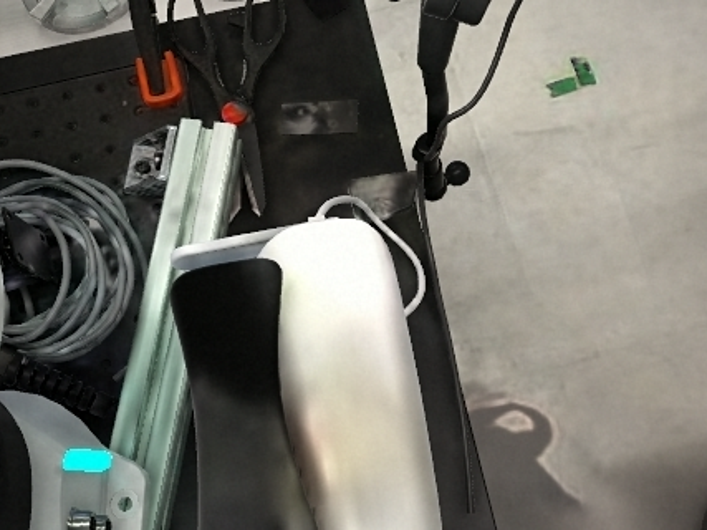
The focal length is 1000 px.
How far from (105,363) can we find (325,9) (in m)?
0.306

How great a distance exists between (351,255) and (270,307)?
49mm

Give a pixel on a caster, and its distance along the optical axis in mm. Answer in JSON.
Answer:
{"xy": [20, 239], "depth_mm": 638}

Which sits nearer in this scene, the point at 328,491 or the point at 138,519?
the point at 328,491

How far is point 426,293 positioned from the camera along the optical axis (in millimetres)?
675

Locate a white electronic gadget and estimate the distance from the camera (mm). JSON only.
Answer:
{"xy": [305, 441], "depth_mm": 475}

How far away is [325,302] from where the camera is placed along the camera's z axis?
493 millimetres

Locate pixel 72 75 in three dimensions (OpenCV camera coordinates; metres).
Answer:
(-0.209, -0.141, 0.736)

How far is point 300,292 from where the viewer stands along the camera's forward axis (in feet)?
1.624

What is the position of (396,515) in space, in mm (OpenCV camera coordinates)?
(20, 116, 463)

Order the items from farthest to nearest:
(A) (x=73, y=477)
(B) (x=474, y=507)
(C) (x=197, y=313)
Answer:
(B) (x=474, y=507) > (A) (x=73, y=477) > (C) (x=197, y=313)

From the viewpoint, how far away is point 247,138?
27.77 inches

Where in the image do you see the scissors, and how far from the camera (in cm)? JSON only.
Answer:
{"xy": [244, 123], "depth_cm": 71.0}

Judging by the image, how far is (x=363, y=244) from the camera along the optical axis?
0.508 m

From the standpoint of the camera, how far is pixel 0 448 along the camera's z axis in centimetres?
45.8

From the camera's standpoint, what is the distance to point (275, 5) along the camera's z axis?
0.748 metres

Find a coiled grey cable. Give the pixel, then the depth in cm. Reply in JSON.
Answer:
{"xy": [100, 330], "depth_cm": 64.6}

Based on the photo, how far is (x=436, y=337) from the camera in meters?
0.666

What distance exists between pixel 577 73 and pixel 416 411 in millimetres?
1106

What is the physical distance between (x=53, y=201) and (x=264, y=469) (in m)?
0.296
